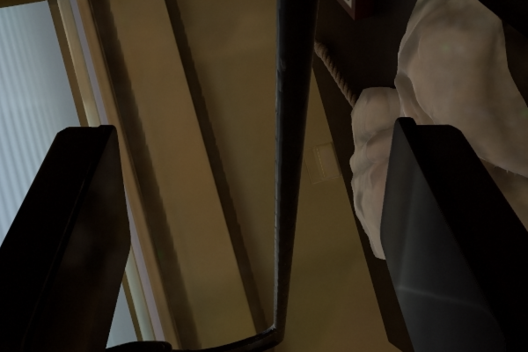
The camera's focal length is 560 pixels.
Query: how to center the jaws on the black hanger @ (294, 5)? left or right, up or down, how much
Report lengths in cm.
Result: Right 0.5 centimeters, up 2.0 centimeters.
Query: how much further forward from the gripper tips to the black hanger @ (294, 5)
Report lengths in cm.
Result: 1.7 centimeters.
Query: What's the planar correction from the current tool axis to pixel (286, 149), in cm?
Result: Right 0.7 centimeters, down 2.1 centimeters.
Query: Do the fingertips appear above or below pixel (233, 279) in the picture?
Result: Above.
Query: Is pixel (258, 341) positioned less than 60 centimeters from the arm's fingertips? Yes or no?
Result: Yes.
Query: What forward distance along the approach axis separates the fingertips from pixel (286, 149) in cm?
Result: 4.0 centimeters.
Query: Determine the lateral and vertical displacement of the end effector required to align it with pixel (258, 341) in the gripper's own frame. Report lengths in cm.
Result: Right 0.5 centimeters, down 24.0 centimeters.
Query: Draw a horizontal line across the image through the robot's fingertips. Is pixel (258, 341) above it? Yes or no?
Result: No.
